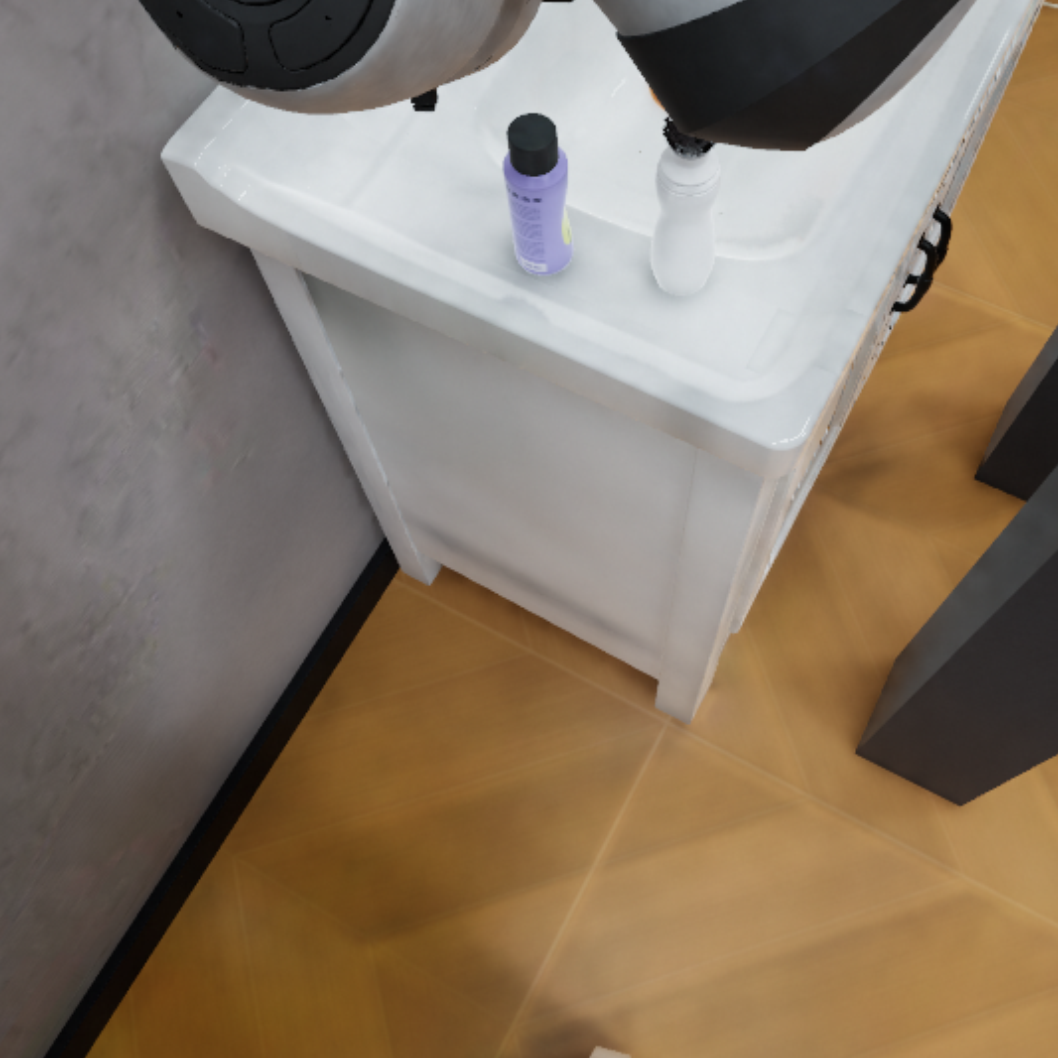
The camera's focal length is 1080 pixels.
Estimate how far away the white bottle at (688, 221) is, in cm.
70.1
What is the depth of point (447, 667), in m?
1.43
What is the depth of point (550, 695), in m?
1.41
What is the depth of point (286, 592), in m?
1.25
